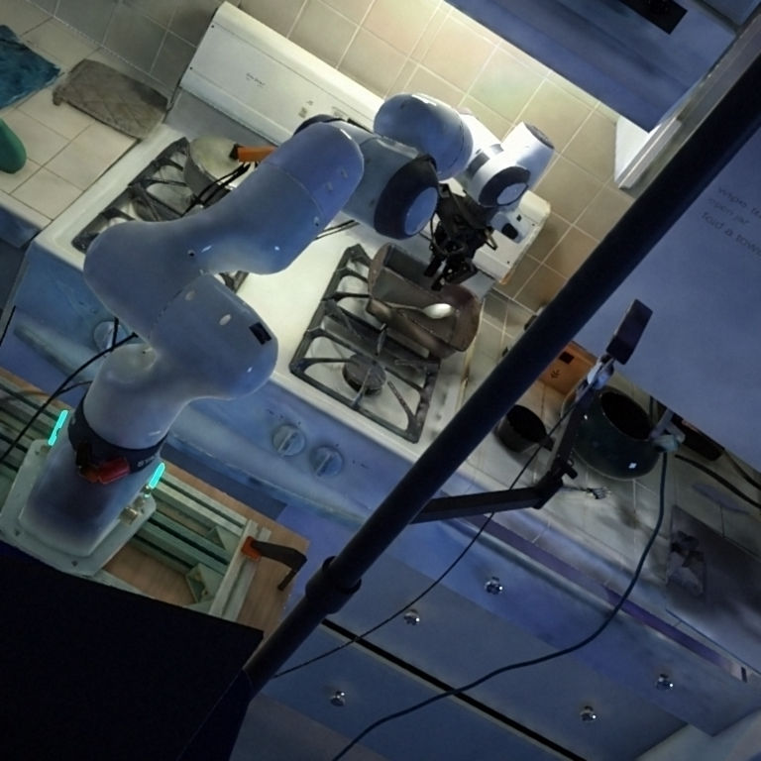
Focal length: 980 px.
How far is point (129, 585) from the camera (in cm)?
125.7
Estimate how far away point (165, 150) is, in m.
1.914
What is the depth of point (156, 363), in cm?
113.2
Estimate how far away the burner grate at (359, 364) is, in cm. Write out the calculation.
Actual size ≈ 25.9 cm
Edge pixels: (304, 332), (429, 404)
Size in the image = √((429 − 304)² + (404 − 332)²) = 144 px
Distance = focal length × actual size / size in the image = 980 × 25.9 / 144 = 176.3 cm
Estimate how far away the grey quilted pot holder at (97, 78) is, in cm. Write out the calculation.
Actual size ≈ 19.5 cm
Edge pixels: (65, 78), (163, 119)
Size in the image = √((163 − 65)² + (119 − 78)²) = 106 px
Distance = focal length × actual size / size in the image = 980 × 19.5 / 106 = 180.3 cm
